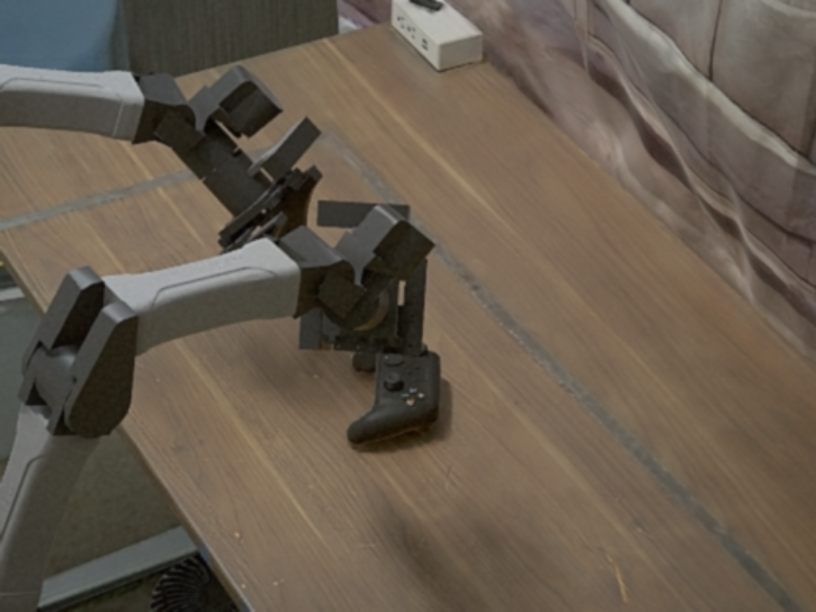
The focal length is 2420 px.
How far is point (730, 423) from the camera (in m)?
2.701
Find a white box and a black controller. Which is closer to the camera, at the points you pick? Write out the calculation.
White box: at (429, 27), depth ≈ 328.9 cm
Black controller: at (398, 403), depth ≈ 264.8 cm
Depths: 264.8 < 328.9
Closer to the camera: black controller
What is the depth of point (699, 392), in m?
2.744
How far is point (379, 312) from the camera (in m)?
2.347
